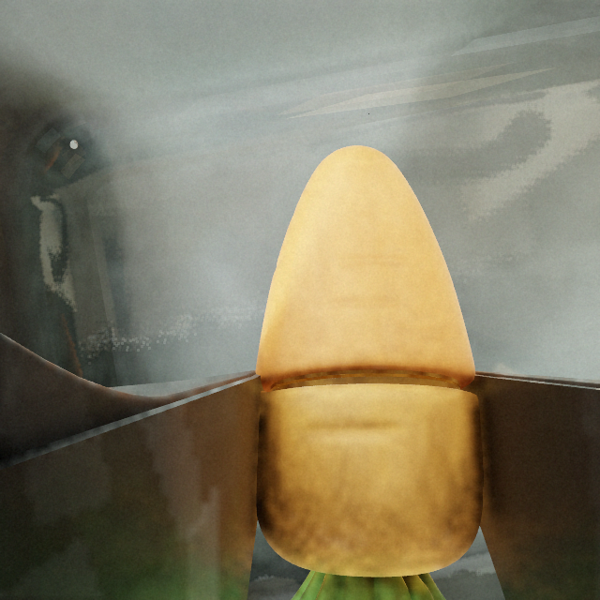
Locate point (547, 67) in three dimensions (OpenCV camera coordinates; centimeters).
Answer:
(7.1, -6.6, 16.0)

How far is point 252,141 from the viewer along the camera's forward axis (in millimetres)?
159

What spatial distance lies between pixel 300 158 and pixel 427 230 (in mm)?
74

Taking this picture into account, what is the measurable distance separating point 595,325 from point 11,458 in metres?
0.163

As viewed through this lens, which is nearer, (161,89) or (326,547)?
(326,547)

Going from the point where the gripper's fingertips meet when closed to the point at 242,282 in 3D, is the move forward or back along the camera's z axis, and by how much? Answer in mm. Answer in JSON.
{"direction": "forward", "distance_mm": 54}

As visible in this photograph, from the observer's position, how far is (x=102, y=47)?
0.437 feet

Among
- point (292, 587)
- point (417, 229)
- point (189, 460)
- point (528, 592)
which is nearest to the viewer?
point (189, 460)

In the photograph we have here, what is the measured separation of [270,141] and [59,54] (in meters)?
0.057

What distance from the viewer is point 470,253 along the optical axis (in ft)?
0.513

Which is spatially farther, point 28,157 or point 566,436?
point 28,157

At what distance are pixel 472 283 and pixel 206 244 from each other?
7.5 cm

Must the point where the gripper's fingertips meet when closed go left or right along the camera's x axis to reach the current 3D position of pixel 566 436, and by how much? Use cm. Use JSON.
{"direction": "right", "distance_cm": 1.9}

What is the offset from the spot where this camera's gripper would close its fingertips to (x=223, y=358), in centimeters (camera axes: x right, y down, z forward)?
(-3.1, -0.1, 5.2)

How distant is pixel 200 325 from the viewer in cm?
15.5

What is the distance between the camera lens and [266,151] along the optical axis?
0.159 m

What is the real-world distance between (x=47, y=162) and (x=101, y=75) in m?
0.029

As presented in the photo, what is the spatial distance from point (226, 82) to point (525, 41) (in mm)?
83

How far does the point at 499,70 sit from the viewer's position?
6.25 inches

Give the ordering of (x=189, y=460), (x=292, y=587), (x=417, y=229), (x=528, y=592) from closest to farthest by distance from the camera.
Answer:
(x=189, y=460)
(x=528, y=592)
(x=417, y=229)
(x=292, y=587)

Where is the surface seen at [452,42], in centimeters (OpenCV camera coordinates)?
(4.1, -7.0, 15.2)

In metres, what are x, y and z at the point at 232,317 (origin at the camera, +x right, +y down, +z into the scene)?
(-0.019, 0.005, 0.155)

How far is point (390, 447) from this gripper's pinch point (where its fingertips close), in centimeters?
2.7

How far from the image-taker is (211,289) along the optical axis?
0.510ft

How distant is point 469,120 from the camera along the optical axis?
6.29 inches

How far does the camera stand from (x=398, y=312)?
0.081 metres
